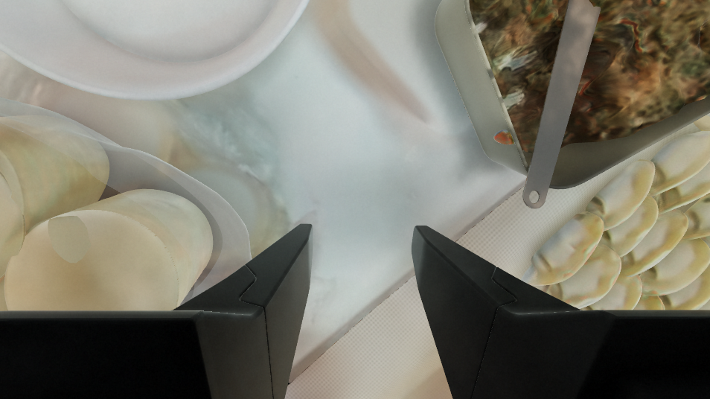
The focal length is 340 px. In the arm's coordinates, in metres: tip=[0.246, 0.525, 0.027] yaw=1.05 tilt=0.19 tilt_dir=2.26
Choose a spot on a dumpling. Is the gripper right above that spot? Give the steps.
Dumpling: pixel (621, 186)
Going straight down, the gripper lands at: (339, 178)
Gap right in the image: about 0.189 m
Gap up in the image: about 0.001 m
Image right, in the arm's axes = (cos(yaw), sin(yaw)) = (cos(1.05), sin(1.05)) = (0.498, 0.867)
Image up, in the arm's axes = (-sin(yaw), cos(yaw)) = (-0.867, 0.498)
Move = gap right * image right + gap up * image up = 0.189 * (0.498, 0.867) + 0.001 * (-0.867, 0.498) = (0.093, 0.164) m
Goal = tip + move = (0.246, 0.525) + (0.093, 0.164) = (0.339, 0.689) m
Distance to move = sqrt(0.093^2 + 0.164^2) = 0.189 m
Lined up (within 0.02 m)? 0.189 >= 0.02, so no
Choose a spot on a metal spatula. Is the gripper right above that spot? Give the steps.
Metal spatula: pixel (563, 100)
Going straight down, the gripper lands at: (339, 178)
Gap right in the image: about 0.113 m
Gap up in the image: about 0.052 m
Image right, in the arm's axes = (cos(yaw), sin(yaw)) = (cos(1.05), sin(1.05)) = (0.498, 0.867)
Image up, in the arm's axes = (-sin(yaw), cos(yaw)) = (-0.867, 0.498)
Move = gap right * image right + gap up * image up = 0.113 * (0.498, 0.867) + 0.052 * (-0.867, 0.498) = (0.011, 0.124) m
Goal = tip + move = (0.246, 0.525) + (0.011, 0.124) = (0.257, 0.649) m
Distance to move = sqrt(0.011^2 + 0.124^2) = 0.124 m
Lined up (within 0.02 m)? 0.124 >= 0.02, so no
